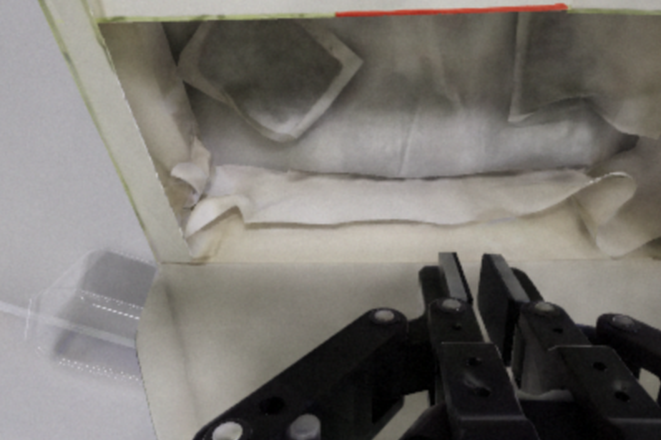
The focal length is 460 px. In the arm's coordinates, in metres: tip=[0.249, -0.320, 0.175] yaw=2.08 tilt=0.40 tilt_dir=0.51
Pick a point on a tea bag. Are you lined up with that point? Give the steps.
Tea bag: pixel (279, 93)
Spot straight below the gripper: (443, 149)
Error right in the picture ≈ -0.077 m
Error up in the picture ≈ 0.033 m
Picture right, in the arm's axes = (cos(yaw), sin(yaw)) = (cos(2.08), sin(2.08)) = (-0.487, 0.873)
Picture up, in the arm's axes = (-sin(yaw), cos(yaw)) = (-0.873, -0.487)
Move = error right · picture right + error up · picture up = -0.077 · (-0.487, 0.873) + 0.033 · (-0.873, -0.487) = (0.009, -0.083) m
Target = tip + move = (0.249, -0.320) + (0.009, -0.083) = (0.258, -0.403) m
Length of the move = √(0.009² + (-0.083)²) = 0.083 m
Lined up (within 0.02 m)? 0.083 ≥ 0.02, so no
